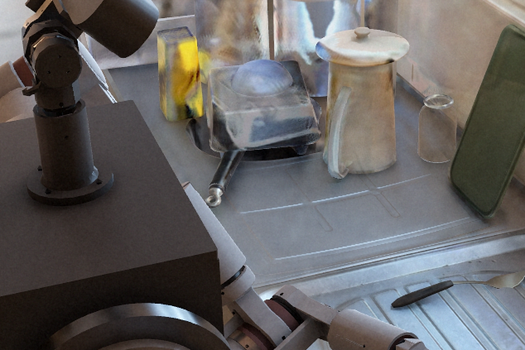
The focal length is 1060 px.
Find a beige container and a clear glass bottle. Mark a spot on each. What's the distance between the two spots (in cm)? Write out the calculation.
Beige container: pixel (347, 149), depth: about 185.2 cm
Clear glass bottle: pixel (433, 125), depth: about 184.0 cm
Difference in the image plane: about 15.3 cm
Depth difference = 185.2 - 184.0 = 1.2 cm
Total distance = sqrt(difference in the image plane^2 + depth difference^2) = sqrt(15.3^2 + 1.2^2) = 15.3 cm
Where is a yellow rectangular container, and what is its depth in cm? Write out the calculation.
Pixel: (186, 85)
Opposite edges: (173, 28), (183, 119)
Span in the image = sqrt((183 - 173)^2 + (119 - 28)^2) = 92 px
Actual span: about 17.9 cm
Depth = focal length * actual span / span in the image = 1060 * 17.9 / 92 = 206.2 cm
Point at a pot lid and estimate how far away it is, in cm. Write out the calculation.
Pixel: (357, 40)
Opposite edges: (315, 47), (408, 47)
Span in the image = 408 - 315 = 93 px
Actual span: about 15.7 cm
Depth = focal length * actual span / span in the image = 1060 * 15.7 / 93 = 178.9 cm
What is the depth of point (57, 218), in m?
0.789
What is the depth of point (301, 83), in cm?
196.3
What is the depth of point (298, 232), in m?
1.713
